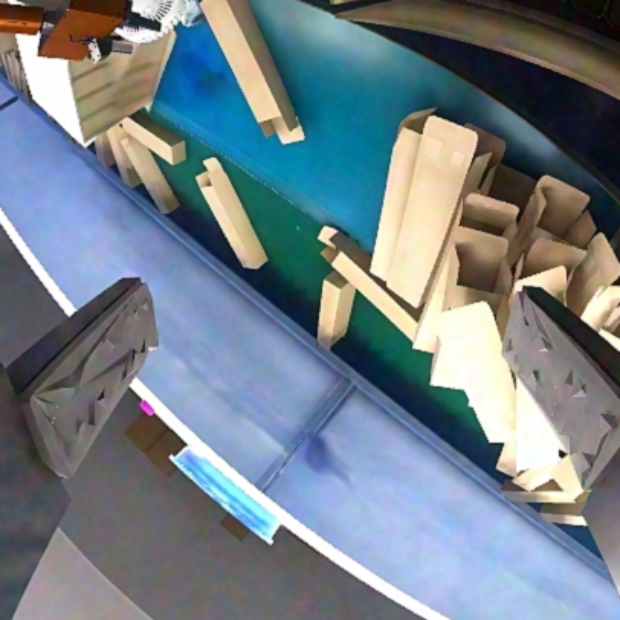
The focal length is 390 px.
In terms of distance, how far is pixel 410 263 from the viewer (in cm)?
57.8

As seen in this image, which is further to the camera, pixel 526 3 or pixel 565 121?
pixel 565 121

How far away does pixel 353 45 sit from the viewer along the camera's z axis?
0.47 m

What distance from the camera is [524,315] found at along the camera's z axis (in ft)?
0.21

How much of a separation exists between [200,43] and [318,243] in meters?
0.51

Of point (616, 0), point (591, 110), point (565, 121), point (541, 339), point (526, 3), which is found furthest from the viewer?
point (565, 121)

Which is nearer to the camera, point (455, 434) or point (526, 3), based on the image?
point (526, 3)

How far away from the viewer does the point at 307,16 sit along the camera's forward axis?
18.44 inches

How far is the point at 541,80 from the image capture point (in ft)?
2.92

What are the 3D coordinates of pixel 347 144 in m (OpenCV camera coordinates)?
(0.061, -0.280, 0.609)

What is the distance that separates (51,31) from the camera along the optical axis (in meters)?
0.35

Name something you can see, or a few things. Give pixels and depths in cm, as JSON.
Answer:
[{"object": "piled carton sleeve", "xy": [429, 222], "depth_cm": 50.0}]

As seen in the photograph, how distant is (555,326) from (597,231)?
51.1 cm

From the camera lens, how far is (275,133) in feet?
2.28

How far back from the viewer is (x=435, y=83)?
436 millimetres

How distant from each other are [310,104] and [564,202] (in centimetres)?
43.0

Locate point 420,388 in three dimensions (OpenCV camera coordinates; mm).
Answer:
(298, 212, 996)

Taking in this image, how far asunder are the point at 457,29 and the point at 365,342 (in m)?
0.83
